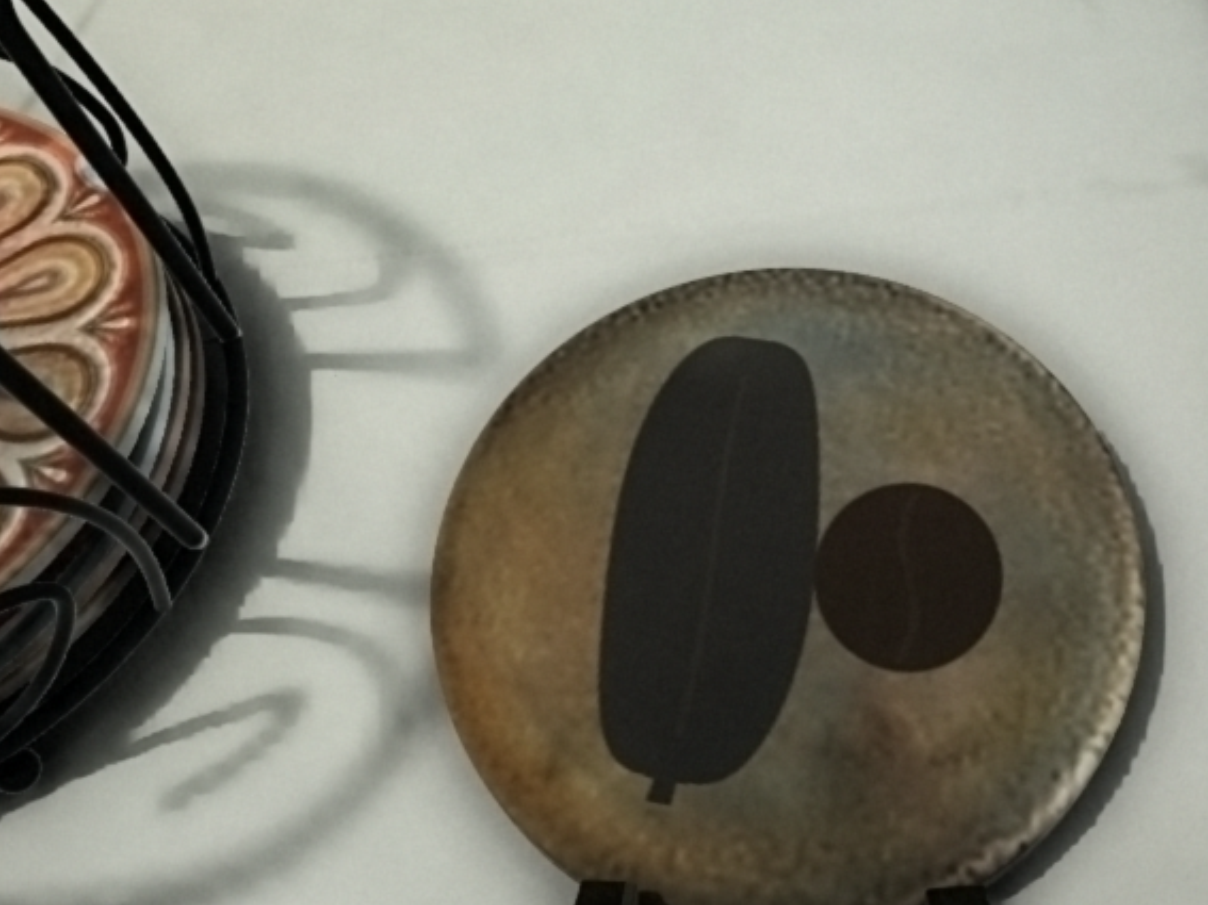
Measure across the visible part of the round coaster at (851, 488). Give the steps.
True span ≈ 10.0 cm
Edge pixels: (480, 432), (1092, 776)
Span in the image = √((1092 - 480)² + (776 - 432)²) = 702 px
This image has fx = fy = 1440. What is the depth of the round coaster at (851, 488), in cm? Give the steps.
Distance from the camera = focal length × true span / span in the image = 1440 × 10.0 / 702 = 20.5 cm
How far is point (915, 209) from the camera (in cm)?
24.9
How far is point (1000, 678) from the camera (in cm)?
19.4
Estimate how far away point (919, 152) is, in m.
0.26
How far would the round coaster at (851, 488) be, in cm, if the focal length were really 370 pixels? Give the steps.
Distance from the camera = focal length × true span / span in the image = 370 × 10.0 / 702 = 5.3 cm
